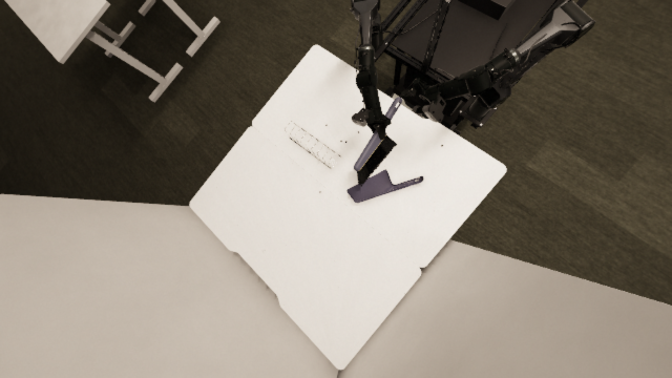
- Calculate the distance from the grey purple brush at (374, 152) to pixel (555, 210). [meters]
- They're about 1.564 m apart.
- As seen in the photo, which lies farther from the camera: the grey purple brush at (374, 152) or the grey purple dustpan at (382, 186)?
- That would be the grey purple dustpan.
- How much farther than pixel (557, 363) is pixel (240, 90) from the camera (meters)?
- 1.912 m more distance.
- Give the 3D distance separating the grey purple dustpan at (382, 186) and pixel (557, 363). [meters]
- I'd say 0.810 m.
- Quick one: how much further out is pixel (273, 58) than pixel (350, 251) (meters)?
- 1.128 m farther.
